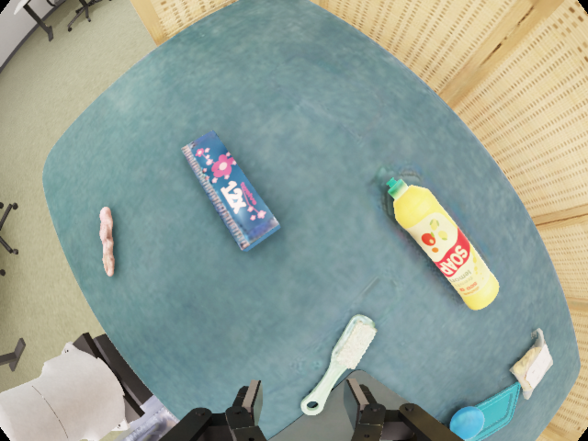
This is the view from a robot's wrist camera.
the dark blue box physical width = 52 millimeters
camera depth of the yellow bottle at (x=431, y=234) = 269 millimeters
